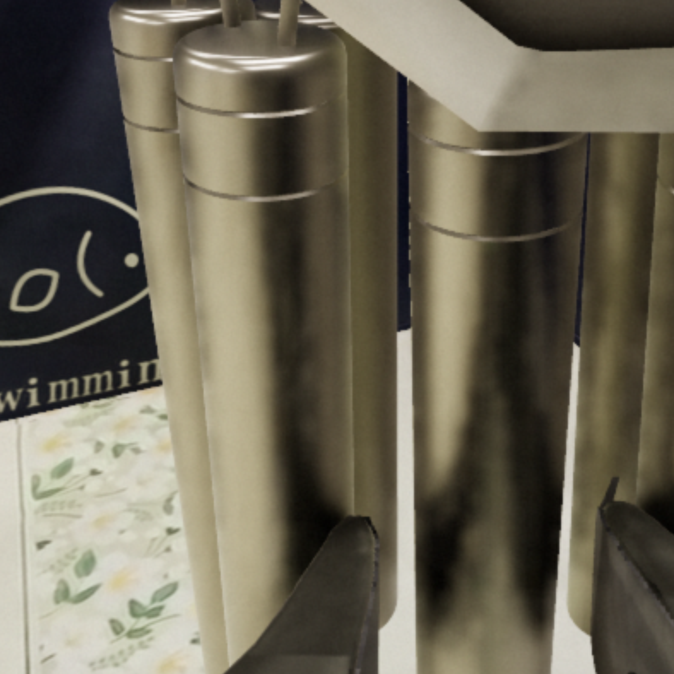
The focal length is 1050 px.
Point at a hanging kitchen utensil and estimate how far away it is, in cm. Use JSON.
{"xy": [242, 77], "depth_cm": 8.6}
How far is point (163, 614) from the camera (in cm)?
57.4
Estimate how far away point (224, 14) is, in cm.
9.4
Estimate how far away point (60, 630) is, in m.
0.565
